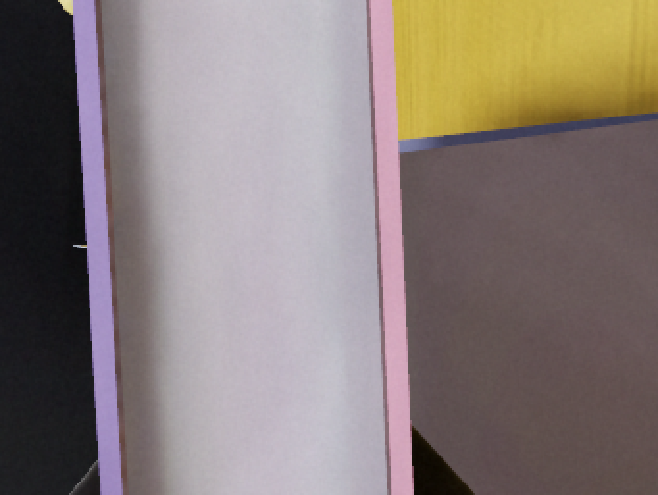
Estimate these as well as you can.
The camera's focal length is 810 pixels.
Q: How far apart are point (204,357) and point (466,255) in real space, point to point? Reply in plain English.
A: That's roughly 21.1cm.
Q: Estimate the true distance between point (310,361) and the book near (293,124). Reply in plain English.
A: approx 2.2cm
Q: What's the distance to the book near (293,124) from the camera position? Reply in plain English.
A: It's about 7.6cm away.
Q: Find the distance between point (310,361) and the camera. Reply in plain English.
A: That's 7.7cm.
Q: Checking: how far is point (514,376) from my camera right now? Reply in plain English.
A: It's roughly 26.3cm from the lens.
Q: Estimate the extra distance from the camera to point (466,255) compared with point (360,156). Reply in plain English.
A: 20.3cm farther.
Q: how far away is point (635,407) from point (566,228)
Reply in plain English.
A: Just about 5.3cm.
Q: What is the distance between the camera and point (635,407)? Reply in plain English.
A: About 22.4cm.
